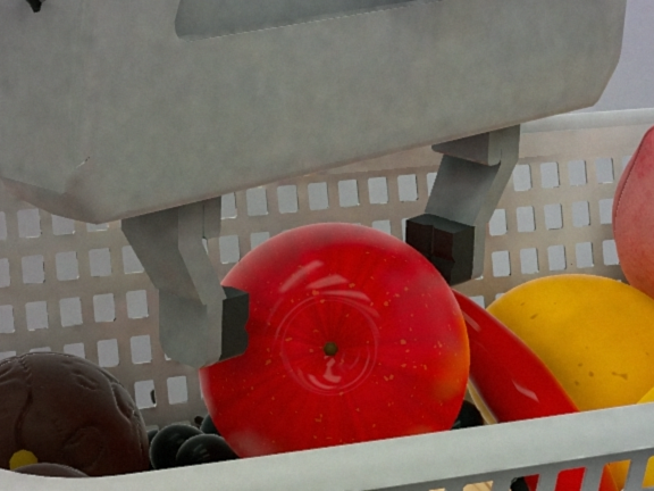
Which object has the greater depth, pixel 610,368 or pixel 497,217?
Pixel 497,217 is the farther one.
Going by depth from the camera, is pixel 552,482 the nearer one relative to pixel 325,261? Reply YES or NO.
YES
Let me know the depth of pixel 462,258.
Estimated at 0.532 meters.
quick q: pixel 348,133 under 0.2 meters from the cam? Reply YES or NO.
NO
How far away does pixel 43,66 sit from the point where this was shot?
About 0.415 meters.
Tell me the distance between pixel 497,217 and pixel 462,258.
0.313 meters or so.
